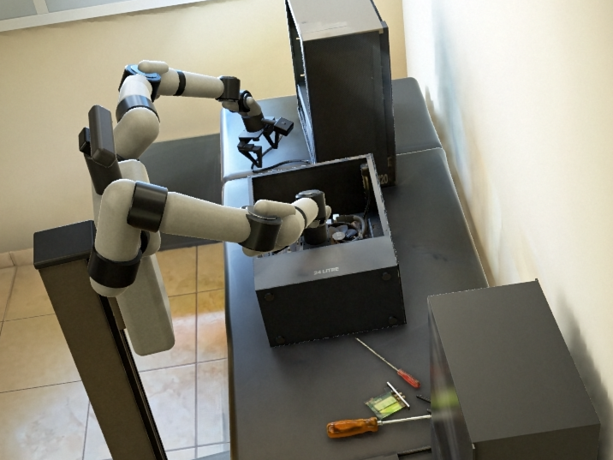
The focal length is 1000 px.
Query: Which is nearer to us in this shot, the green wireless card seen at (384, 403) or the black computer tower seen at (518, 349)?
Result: the black computer tower
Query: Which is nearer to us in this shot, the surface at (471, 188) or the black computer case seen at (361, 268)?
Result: the black computer case seen at (361, 268)
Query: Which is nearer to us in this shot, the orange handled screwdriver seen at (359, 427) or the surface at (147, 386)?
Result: the orange handled screwdriver seen at (359, 427)
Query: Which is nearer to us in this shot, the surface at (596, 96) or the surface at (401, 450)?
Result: the surface at (596, 96)
